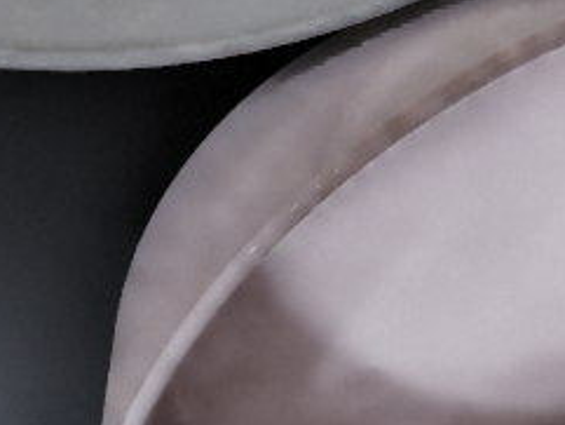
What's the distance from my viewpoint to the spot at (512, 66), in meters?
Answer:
approximately 0.068 m
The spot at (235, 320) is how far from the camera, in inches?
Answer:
approximately 4.9 in
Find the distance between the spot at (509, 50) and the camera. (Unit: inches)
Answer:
approximately 2.7 in
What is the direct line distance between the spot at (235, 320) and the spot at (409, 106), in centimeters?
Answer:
approximately 6.5 cm
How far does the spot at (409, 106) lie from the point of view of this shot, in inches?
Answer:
approximately 2.6 in
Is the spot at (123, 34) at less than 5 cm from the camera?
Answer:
no
